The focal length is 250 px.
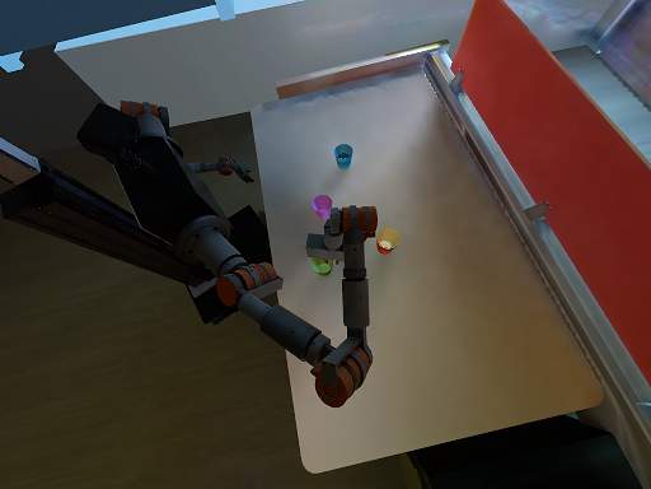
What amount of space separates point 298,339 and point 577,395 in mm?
845

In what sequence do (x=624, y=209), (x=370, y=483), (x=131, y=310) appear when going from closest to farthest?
1. (x=624, y=209)
2. (x=370, y=483)
3. (x=131, y=310)

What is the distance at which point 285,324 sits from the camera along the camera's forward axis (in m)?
0.55

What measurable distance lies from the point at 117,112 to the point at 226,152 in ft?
5.55

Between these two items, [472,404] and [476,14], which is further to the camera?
[476,14]

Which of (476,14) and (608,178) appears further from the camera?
(476,14)

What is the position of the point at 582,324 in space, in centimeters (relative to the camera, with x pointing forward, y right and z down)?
(76.5, 78.5, 24.2)

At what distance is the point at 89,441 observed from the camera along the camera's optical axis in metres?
1.45

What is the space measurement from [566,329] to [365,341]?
2.344 feet

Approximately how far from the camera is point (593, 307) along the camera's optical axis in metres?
0.76

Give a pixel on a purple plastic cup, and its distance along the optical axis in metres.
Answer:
[323, 209], 1.022 metres

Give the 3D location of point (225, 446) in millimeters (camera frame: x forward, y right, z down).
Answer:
(1380, -549, 1109)

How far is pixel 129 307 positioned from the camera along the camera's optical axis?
1.73 metres

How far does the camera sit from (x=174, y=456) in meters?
1.38

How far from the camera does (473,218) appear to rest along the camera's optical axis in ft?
3.12

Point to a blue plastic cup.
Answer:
[342, 154]

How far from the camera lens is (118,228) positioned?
75.6 centimetres

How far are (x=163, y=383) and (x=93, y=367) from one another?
0.50 meters

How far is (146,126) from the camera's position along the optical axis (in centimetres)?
93.1
